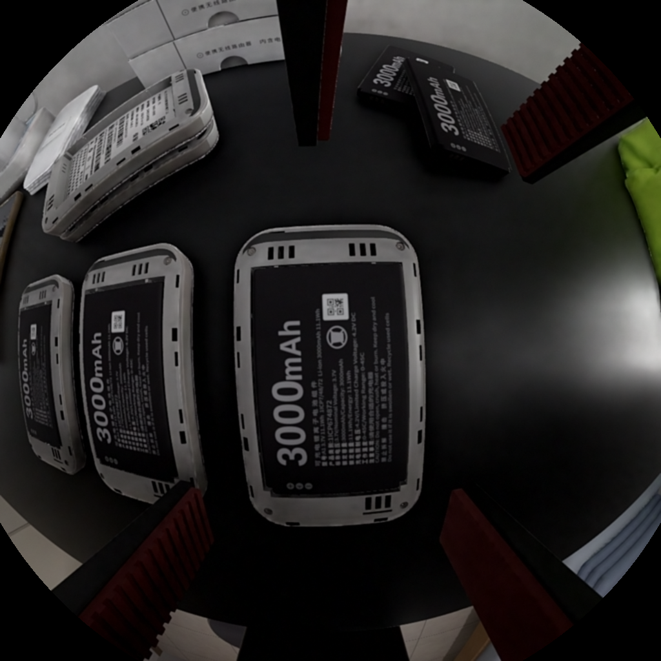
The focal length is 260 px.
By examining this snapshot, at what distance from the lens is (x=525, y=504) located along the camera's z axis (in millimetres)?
91

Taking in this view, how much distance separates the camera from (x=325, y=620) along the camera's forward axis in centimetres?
8.6

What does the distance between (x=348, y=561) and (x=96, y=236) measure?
0.686 feet

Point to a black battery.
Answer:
[135,419]

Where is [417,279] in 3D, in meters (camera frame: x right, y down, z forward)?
(0.029, -0.017, 0.084)

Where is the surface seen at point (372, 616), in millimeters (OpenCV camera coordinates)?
(24, 166, 86)

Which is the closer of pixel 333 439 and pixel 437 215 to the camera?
pixel 333 439

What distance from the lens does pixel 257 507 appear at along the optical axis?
78mm

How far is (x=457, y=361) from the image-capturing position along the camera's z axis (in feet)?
0.31

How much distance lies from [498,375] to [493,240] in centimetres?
6.0

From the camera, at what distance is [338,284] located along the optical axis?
3.17 inches

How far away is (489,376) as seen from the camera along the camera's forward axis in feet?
0.31

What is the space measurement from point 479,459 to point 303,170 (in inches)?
5.83

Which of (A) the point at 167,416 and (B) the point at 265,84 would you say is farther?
(B) the point at 265,84

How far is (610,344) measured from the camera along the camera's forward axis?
0.10 m

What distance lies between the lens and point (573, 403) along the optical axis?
0.311 feet

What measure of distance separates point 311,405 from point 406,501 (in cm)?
5.2
